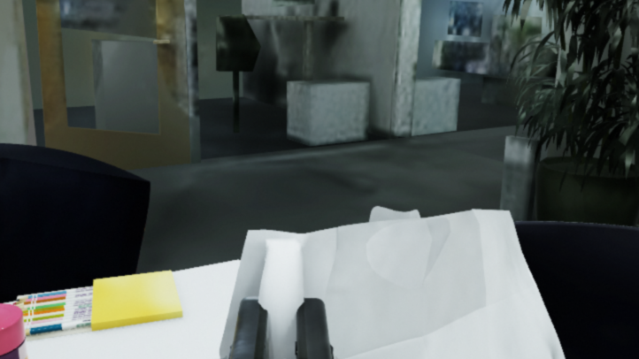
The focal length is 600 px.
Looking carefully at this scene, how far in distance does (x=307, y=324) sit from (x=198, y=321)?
0.601 metres

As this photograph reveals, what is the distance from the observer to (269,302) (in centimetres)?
12.9

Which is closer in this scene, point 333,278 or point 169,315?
point 333,278

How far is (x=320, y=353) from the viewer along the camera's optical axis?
11.0 centimetres

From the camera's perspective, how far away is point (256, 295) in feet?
0.462

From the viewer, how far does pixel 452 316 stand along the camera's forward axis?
7.73 inches

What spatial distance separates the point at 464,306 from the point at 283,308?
0.321 feet

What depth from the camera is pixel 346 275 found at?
154 mm

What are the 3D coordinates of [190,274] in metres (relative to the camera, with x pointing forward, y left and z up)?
(0.816, 0.176, -0.131)

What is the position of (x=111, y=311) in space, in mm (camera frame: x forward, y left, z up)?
(685, 241, -154)

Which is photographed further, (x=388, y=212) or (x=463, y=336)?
(x=463, y=336)

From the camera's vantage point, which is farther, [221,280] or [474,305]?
[221,280]

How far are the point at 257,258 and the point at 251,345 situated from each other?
0.029m

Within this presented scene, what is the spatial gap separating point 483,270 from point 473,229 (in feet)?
0.061

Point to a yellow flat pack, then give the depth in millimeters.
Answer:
[114,295], 724 millimeters

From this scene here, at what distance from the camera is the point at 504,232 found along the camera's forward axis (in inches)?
10.19

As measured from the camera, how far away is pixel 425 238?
0.564ft

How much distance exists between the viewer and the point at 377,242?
16.0cm
